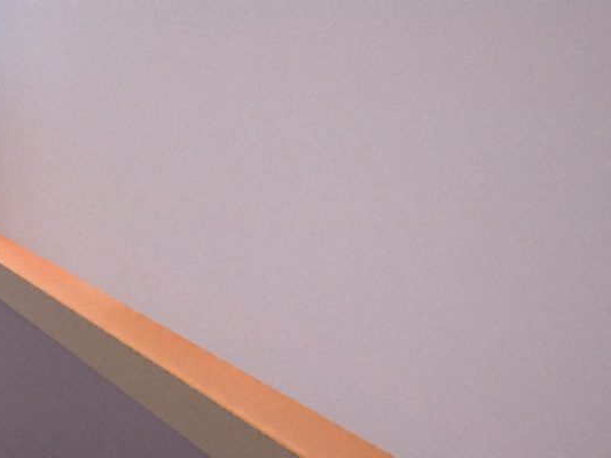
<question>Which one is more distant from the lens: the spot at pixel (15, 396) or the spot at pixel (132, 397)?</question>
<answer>spot at pixel (15, 396)</answer>
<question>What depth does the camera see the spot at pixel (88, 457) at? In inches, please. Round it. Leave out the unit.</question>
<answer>6</answer>
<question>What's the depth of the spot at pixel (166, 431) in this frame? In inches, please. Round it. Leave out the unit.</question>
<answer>5</answer>
